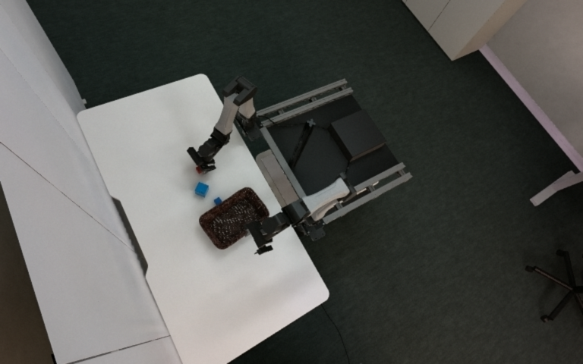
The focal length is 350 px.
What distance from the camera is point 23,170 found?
0.652m

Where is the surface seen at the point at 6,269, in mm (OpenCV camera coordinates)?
(-1390, 428, 1683)

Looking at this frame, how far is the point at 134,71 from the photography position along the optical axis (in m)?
2.745

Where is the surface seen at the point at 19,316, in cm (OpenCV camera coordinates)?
(-126.5, 62.6, 160.4)

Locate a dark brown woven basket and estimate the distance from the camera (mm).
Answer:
[249, 200], 1728 mm

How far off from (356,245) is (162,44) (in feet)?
7.468

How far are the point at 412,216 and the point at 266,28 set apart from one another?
2.109 metres

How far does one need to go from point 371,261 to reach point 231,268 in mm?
1282

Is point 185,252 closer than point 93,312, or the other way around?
point 93,312

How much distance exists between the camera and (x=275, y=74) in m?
2.998

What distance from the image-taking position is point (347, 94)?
205.9 cm

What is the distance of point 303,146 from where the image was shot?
63.15 inches

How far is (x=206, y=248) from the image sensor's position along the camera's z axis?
161.1 centimetres

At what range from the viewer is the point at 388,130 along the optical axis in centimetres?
300.4

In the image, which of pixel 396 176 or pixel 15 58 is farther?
pixel 396 176

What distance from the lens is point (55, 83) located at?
1.571 metres

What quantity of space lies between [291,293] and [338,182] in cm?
63.6
